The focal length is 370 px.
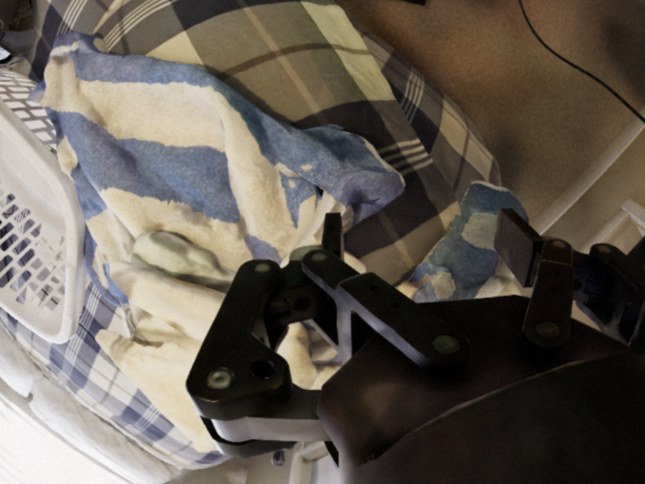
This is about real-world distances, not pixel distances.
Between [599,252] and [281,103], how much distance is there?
0.315 meters

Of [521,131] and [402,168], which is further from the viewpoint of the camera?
[521,131]

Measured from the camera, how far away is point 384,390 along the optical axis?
74 mm

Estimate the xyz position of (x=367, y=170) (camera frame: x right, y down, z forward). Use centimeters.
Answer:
(3.7, -5.9, 29.8)

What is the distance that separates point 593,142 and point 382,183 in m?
1.344

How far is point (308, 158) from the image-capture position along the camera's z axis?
31.3cm

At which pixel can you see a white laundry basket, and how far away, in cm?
[13, 150], 67.5 cm

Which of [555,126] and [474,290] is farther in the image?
[555,126]

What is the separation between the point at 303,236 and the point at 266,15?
25.7 centimetres

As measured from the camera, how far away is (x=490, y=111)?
1140mm

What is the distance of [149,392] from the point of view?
32.1cm

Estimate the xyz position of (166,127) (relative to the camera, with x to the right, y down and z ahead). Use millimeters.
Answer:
(-158, -109, 338)

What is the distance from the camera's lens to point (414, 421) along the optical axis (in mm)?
66

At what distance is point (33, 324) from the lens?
1.854 feet

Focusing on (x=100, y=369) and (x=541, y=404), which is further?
(x=100, y=369)

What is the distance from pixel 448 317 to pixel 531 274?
6.1cm

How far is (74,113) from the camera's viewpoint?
337mm

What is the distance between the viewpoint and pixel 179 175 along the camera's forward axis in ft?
1.058
